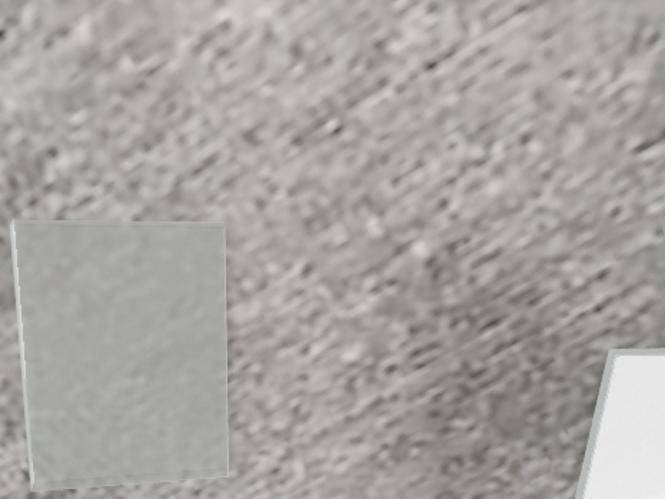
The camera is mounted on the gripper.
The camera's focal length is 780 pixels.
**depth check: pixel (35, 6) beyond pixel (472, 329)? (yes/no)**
no

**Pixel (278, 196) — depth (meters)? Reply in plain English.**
Looks like 0.131 m.

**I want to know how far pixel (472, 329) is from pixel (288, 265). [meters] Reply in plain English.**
Around 0.036 m, point to point.

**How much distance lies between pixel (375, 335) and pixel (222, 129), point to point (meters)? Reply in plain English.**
Straight line: 0.046 m.

